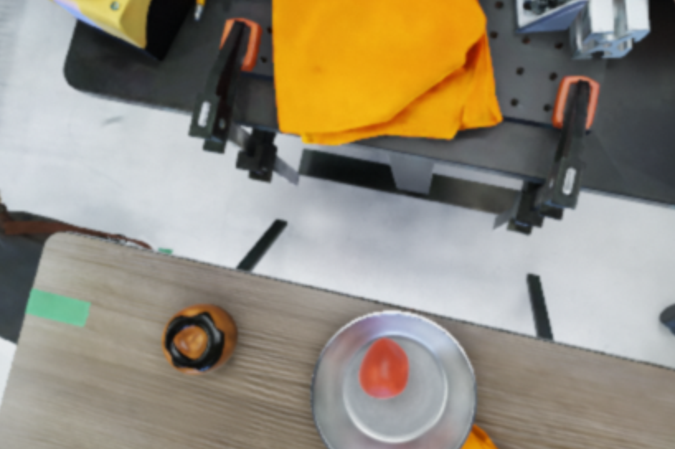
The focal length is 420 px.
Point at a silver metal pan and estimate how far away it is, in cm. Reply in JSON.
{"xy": [390, 426], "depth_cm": 36.0}
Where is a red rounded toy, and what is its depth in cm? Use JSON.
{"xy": [380, 382], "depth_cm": 32.4}
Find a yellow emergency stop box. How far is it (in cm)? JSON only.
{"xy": [142, 9], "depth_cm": 31.4}
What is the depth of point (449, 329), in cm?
36.5
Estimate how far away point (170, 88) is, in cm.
35.2
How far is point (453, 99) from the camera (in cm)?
31.0
